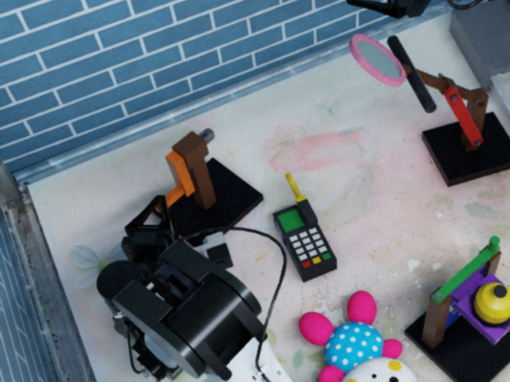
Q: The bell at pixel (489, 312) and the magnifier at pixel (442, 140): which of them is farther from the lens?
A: magnifier
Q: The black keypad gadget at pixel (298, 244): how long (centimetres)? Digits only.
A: 12.1
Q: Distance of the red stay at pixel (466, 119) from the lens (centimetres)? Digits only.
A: 108.9
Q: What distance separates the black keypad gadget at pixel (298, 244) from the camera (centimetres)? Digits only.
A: 107.8
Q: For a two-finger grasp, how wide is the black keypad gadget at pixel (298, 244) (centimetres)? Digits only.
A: 6.3
